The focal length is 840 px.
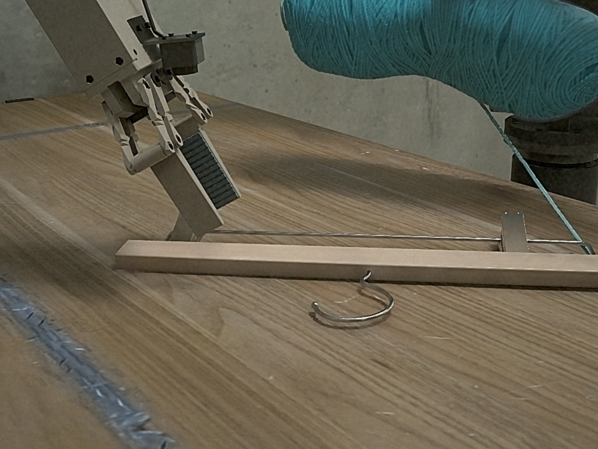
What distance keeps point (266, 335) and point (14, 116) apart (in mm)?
729

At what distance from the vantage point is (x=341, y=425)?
0.403 meters

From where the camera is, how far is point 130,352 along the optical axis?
47.3cm

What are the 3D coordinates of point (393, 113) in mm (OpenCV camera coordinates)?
(184, -217, 1627)

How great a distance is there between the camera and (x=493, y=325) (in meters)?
0.504

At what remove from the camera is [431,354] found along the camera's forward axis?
46.9cm

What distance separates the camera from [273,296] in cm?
54.5

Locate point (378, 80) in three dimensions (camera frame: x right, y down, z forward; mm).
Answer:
(150, -273, 1583)

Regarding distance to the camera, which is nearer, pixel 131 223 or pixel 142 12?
pixel 142 12

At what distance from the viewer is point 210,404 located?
1.381 feet

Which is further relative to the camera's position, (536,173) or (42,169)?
(536,173)

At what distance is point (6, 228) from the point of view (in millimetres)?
672

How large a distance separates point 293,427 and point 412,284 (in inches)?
7.40

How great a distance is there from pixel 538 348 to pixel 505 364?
2.9 centimetres

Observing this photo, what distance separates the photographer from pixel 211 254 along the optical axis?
0.579 meters

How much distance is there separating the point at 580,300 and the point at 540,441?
0.170m

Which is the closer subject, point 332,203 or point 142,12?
point 142,12
